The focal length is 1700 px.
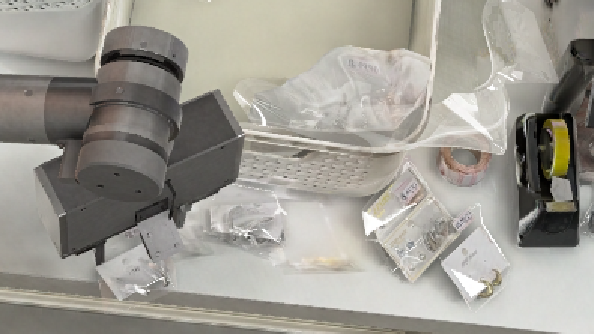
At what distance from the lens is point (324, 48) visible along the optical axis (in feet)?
5.025

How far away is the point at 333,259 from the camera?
4.754 feet

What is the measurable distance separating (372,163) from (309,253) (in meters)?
0.104

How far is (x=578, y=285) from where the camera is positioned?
1.461m

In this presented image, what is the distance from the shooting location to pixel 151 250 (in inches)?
50.66

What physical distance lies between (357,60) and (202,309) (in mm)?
282

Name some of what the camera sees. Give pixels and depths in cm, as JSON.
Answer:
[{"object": "black tape dispenser", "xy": [542, 146], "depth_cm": 146.0}, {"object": "plastic bag", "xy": [348, 86], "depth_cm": 139.2}]

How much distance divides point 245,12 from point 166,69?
1.522 ft

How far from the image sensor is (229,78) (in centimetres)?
150.9

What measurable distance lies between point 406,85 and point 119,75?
390 mm

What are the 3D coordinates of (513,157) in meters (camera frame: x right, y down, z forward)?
(0.188, -0.008, 1.476)

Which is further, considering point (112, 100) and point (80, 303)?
point (80, 303)

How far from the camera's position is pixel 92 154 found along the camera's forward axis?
1.050 metres

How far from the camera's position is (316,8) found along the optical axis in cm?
154.9

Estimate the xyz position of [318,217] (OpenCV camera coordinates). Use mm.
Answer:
(18, 43, 1464)

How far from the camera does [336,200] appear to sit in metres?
1.472

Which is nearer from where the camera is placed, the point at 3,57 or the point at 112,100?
the point at 112,100
